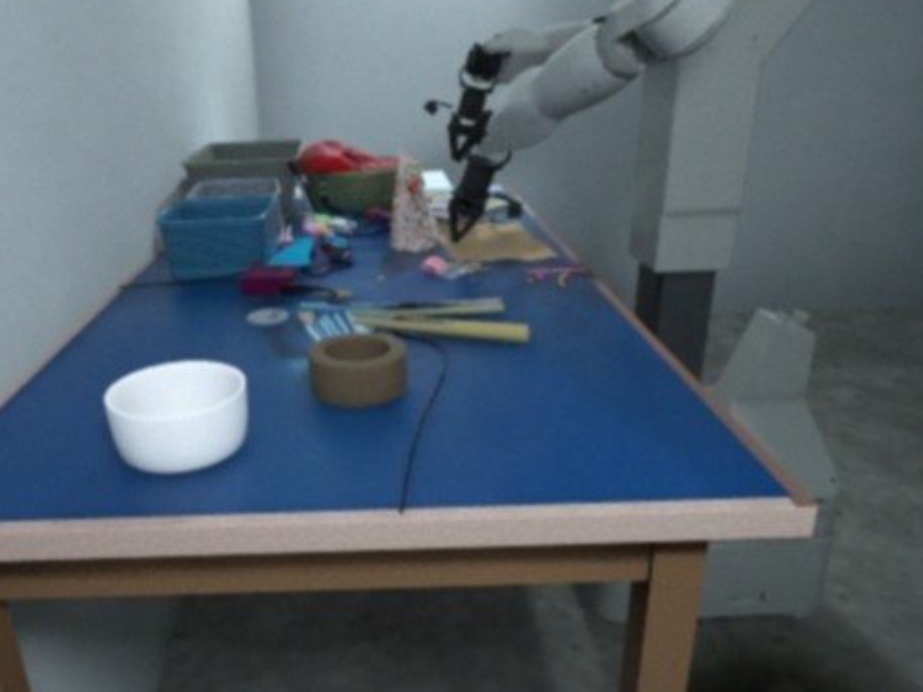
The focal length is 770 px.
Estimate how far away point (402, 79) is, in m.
3.26
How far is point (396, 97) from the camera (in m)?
3.29
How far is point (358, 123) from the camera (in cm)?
333.2
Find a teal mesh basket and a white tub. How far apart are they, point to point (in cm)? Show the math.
Teal mesh basket: at (247, 223), depth ≈ 134.5 cm
White tub: at (151, 422), depth ≈ 71.9 cm
Gap across the image ≈ 29.9 cm
Depth gap = 134.5 − 71.9 = 62.6 cm
Straight-line distance = √(gap across the image² + depth gap²) = √(29.9² + 62.6²) = 69.4 cm
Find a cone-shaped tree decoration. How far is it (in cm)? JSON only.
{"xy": [412, 215], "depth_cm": 150.7}
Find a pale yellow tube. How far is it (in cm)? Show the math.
Position in the image: (410, 323)
Opposite edges: (353, 316), (529, 334)
Span in pixels = √((529 − 353)² + (334 − 316)²) = 177 px
True span ≈ 25.1 cm
Depth = focal length × true span ÷ span in pixels = 770 × 25.1 ÷ 177 = 109.2 cm
